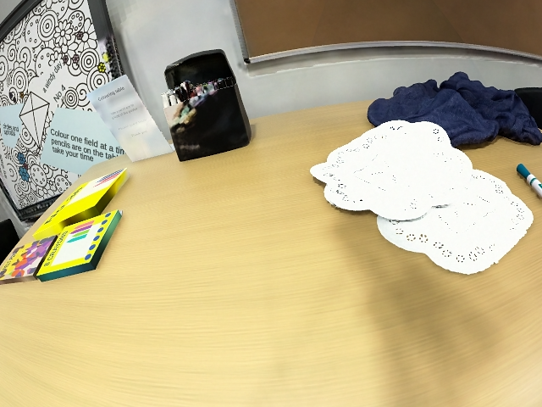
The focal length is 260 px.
With the doily at (x=438, y=180) as zero, what's the depth of the spot at pixel (x=26, y=91)? Tell me briefly. Around 36.9 centimetres deeper.
What is the distance between the camera and the navy blue cloth at (x=492, y=118)? Tell me briefly. About 46.4 centimetres.
How far does the spot at pixel (x=268, y=337) lie from the point of view of this shot? Tell me briefly. About 21.0 centimetres from the camera.
Compare the depth of the spot at pixel (x=373, y=23) and the spot at pixel (x=240, y=387); which is closer to the camera? Tell me briefly. The spot at pixel (x=240, y=387).
Estimate the distance from the camera to the white paper doilies at (x=494, y=225). Tell me briefly. About 23.9 centimetres.
I'm wondering how far the navy blue cloth at (x=492, y=118) is from the white paper doilies at (x=494, y=225). Tell me briefly. About 43.6 centimetres apart.
What's the distance to the sign at (x=127, y=120) from the camera position? Tell me briefly. 67.4 centimetres or so.
I want to know how far the spot at pixel (x=58, y=8) is from the camera. Tell me briefly. About 53.6 centimetres.
